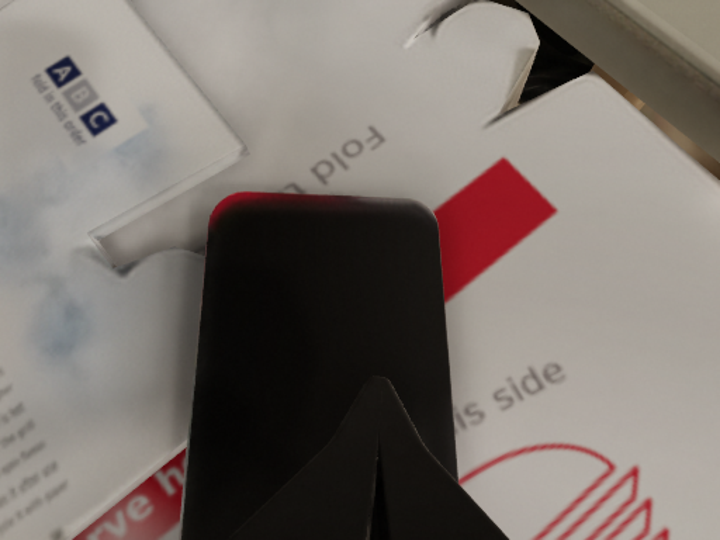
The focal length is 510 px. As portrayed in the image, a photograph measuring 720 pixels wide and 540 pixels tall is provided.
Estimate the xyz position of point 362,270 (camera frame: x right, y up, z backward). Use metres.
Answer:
(0.001, 0.000, -0.160)

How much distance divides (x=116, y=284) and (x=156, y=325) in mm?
20

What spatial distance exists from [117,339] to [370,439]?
10.9 cm

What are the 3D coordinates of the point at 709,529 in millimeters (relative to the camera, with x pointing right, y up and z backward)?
(101, -75, -147)

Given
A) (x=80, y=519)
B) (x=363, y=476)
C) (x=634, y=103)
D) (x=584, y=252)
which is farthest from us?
(x=634, y=103)

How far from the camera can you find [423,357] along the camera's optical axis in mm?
156

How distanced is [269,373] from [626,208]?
0.13 metres

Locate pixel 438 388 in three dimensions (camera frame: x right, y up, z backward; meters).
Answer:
(0.024, -0.036, -0.155)

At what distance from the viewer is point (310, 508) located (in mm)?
62

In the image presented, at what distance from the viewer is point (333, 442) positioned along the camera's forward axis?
0.08 meters

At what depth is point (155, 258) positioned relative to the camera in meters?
0.17

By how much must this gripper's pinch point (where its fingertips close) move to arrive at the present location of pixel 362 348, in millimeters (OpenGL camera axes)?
(-3, 6, -37)

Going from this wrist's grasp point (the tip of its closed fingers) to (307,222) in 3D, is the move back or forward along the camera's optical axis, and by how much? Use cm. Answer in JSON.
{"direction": "forward", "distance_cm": 4.4}

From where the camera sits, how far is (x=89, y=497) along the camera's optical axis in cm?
14.5

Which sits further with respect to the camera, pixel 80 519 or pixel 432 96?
pixel 432 96

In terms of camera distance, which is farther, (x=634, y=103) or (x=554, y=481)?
(x=634, y=103)

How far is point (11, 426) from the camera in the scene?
0.15m

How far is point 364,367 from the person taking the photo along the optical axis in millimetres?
153

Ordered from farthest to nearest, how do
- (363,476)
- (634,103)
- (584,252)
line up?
(634,103) → (584,252) → (363,476)

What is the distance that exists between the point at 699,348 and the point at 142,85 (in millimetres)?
210

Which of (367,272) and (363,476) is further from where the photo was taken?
(367,272)

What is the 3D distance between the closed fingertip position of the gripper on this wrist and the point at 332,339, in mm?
39

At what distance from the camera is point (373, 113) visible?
0.19 meters

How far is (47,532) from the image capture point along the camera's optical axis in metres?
0.14

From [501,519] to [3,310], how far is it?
167mm

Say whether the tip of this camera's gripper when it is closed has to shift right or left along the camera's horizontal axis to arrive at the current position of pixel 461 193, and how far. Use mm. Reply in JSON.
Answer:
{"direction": "right", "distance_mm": 32}

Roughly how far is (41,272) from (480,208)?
0.483 feet
